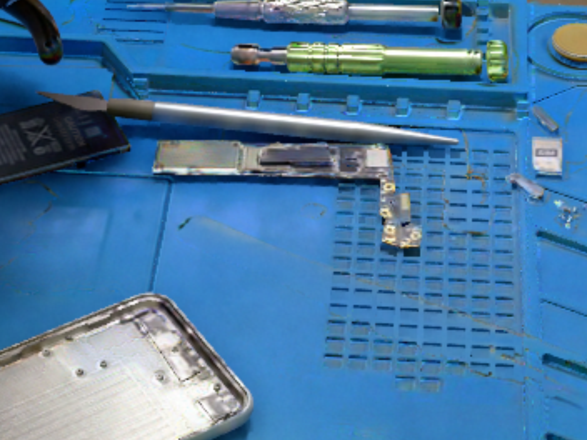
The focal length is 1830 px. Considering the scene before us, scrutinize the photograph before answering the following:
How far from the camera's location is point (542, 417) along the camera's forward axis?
575 millimetres

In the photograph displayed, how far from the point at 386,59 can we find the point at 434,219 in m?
0.081

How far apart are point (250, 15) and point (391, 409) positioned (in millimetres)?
214

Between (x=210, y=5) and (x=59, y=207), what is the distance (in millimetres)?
126

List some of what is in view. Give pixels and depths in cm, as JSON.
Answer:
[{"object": "yellow round disc", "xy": [586, 49], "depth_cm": 71.9}, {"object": "green screwdriver", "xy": [351, 59], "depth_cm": 70.3}, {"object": "silver phone back housing", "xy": [4, 439], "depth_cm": 56.5}, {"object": "silver craft knife", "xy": [179, 117], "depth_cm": 67.9}]

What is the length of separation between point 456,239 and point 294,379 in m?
0.090

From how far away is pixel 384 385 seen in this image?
588 millimetres

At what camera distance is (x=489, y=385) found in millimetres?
588

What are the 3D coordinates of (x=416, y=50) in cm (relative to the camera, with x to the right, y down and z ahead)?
(4.7, -6.5, 70.3)

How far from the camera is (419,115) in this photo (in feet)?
2.276

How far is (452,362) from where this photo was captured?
597 millimetres

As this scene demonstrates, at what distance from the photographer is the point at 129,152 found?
677 millimetres

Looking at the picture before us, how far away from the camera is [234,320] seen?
2.000 feet

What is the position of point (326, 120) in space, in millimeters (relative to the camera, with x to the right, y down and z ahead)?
(12, -37, 678)

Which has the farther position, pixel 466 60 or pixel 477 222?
pixel 466 60

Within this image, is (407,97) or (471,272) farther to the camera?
(407,97)

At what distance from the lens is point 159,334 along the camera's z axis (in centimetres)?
60.0

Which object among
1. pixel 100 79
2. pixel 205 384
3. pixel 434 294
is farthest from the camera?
pixel 100 79
